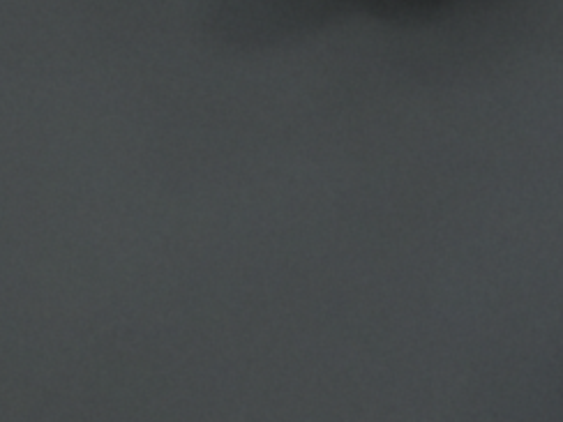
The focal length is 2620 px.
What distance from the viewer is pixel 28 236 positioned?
624mm

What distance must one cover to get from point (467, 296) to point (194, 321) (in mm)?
63

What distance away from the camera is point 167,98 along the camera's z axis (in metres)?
0.642

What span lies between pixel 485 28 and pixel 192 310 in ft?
0.338

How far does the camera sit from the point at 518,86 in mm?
626

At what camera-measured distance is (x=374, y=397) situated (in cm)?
58.1

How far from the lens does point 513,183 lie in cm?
60.9

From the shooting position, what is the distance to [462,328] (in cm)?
58.8

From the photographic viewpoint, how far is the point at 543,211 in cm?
60.3

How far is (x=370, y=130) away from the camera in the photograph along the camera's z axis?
0.626m

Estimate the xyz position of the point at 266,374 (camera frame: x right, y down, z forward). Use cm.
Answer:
(-0.3, 3.7, 59.0)

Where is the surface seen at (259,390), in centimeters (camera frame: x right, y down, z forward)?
(-0.5, 4.0, 58.8)

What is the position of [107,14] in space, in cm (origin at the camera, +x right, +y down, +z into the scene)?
(-4.3, -4.9, 66.1)

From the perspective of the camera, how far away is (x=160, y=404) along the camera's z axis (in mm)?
590
